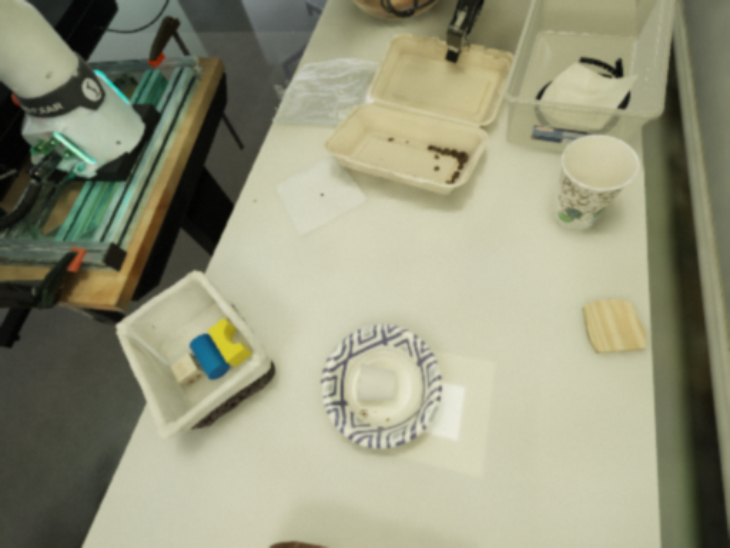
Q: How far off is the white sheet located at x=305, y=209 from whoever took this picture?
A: By my estimate, the white sheet located at x=305, y=209 is 68.7 cm from the camera.
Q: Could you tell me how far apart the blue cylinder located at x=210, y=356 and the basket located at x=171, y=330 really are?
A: The estimated distance from the basket located at x=171, y=330 to the blue cylinder located at x=210, y=356 is 9.0 cm.
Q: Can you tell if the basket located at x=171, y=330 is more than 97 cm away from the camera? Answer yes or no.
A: no
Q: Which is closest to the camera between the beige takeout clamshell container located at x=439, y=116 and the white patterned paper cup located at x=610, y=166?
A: The beige takeout clamshell container located at x=439, y=116 and the white patterned paper cup located at x=610, y=166 differ in depth, and the closer of them is the white patterned paper cup.
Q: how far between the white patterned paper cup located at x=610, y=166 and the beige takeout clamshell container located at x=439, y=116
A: From the white patterned paper cup located at x=610, y=166 to the beige takeout clamshell container located at x=439, y=116 it is 27.7 cm.
